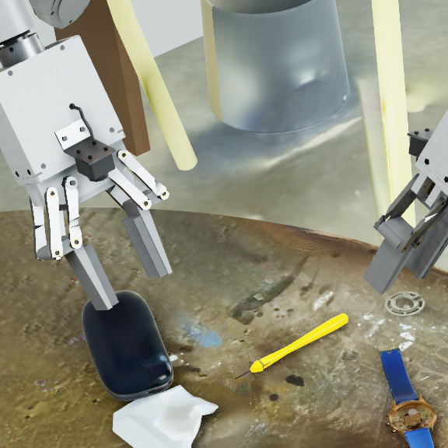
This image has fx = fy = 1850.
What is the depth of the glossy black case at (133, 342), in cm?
156.7
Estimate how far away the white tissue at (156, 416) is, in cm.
159.8
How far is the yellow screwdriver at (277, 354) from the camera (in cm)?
166.4
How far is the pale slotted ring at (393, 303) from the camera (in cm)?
162.4
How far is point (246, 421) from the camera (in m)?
1.509
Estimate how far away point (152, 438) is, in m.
1.483
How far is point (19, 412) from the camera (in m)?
1.536
